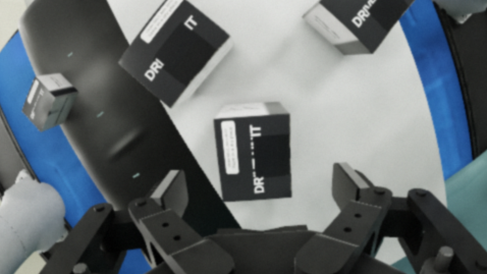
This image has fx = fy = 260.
Between the black box at (259, 128) and pixel (165, 21), my fingertips are closest to the black box at (259, 128).
The gap between the jaw tips and pixel (404, 160) is about 0.163 meters.
